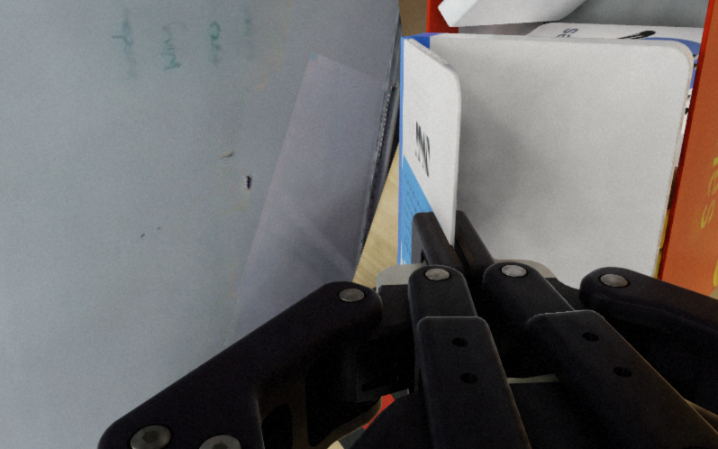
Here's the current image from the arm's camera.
1. in the picture how much farther away the spot at (598,283) is than the spot at (579,429)
A rough figure will do.
About 0.04 m further away.
2. in the picture how much farther away the spot at (148,105) is than the spot at (605,224)
A rough figure will do.
About 0.61 m further away.
3. in the picture how much farther away the spot at (38,432) is than the spot at (635,138)
A rough figure will do.
About 0.73 m further away.
4. How far does the spot at (270,152) lie from the point of view of this shot? A rough figure will do.
Its depth is about 1.01 m.
5. Find the real distance, not the image one, between the spot at (598,283) and the spot at (579,429). A rough figure will do.
Straight line: 0.04 m.
6. Tell me the distance between the spot at (635,138) and the spot at (605,224). A rough figure will do.
It comes to 0.03 m.
